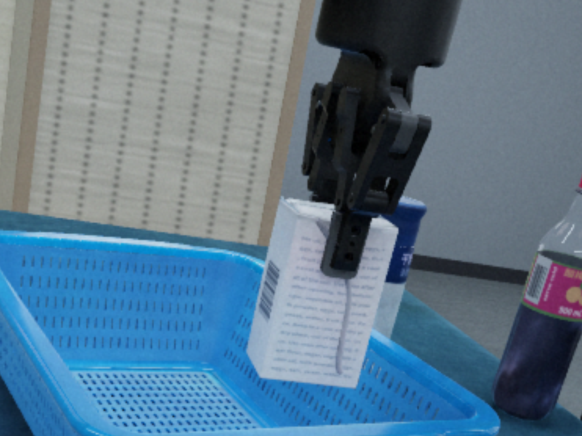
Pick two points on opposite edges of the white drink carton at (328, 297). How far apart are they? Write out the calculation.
Actual size ≈ 7.3 cm
Opposite edges: (260, 282), (376, 309)
Apparent size = √((376 − 260)² + (309 − 282)²) = 119 px
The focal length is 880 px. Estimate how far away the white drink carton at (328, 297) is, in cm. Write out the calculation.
Distance = focal length × actual size / apparent size = 880 × 7.3 / 119 = 54.0 cm
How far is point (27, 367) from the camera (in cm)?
57.0
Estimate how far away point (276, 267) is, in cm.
53.0
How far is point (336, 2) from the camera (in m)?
0.47
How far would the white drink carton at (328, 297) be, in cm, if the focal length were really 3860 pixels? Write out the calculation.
Distance = focal length × actual size / apparent size = 3860 × 7.3 / 119 = 236.8 cm
